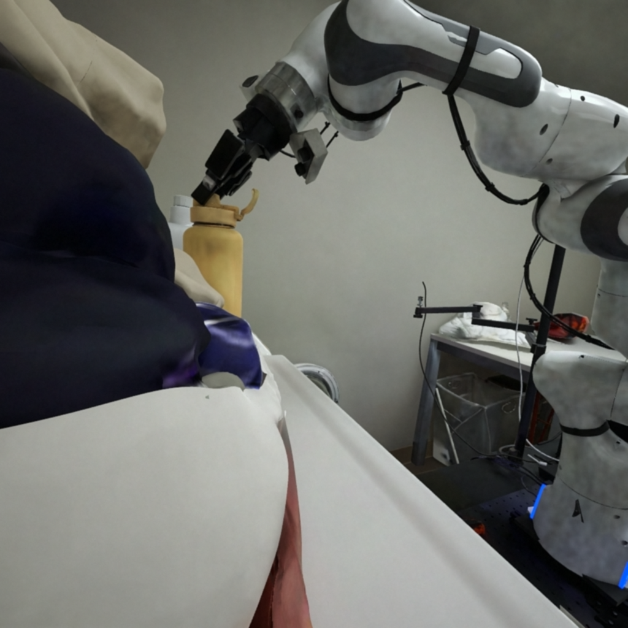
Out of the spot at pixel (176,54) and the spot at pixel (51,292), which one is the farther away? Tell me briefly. Looks like the spot at pixel (176,54).
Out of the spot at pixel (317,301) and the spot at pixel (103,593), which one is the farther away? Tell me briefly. Looks like the spot at pixel (317,301).
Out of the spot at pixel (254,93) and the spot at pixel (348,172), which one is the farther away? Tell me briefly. Looks like the spot at pixel (348,172).
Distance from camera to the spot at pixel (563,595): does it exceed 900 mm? no
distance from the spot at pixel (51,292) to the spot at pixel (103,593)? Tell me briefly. I get 68 mm.
